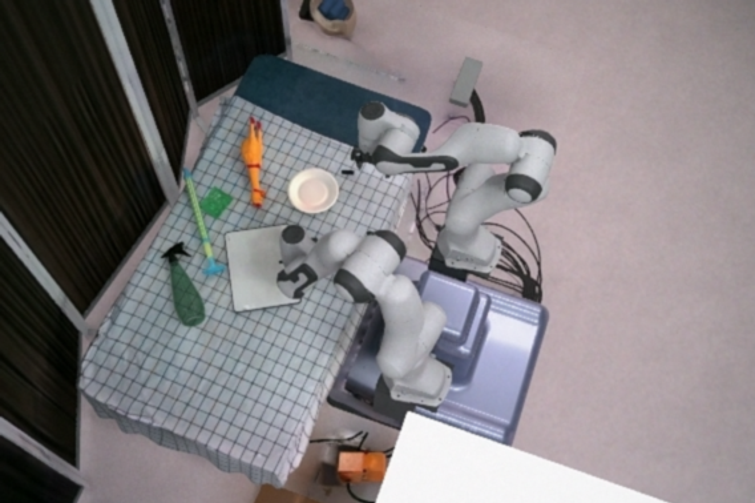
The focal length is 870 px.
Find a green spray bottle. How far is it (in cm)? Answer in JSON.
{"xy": [186, 302], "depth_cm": 274.4}
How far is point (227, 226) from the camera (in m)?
2.963
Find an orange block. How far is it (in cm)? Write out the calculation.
Position in the image: (355, 465)
Endpoints: (337, 466), (385, 466)
Apparent size = 385 - 337 = 48 px
True size ≈ 18.1 cm
Distance from the camera = focal length · true size / apparent size = 870 · 18.1 / 48 = 328.1 cm
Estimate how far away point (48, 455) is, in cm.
285.7
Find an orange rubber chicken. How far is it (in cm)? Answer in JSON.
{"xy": [251, 160], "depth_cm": 301.1}
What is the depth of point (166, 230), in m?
2.938
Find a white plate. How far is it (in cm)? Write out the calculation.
Position in the image: (305, 189)
Endpoints: (296, 207), (329, 174)
Apparent size = √((329 - 296)² + (207 - 174)²) = 47 px
True size ≈ 17.1 cm
Distance from the camera = focal length · true size / apparent size = 870 · 17.1 / 47 = 316.5 cm
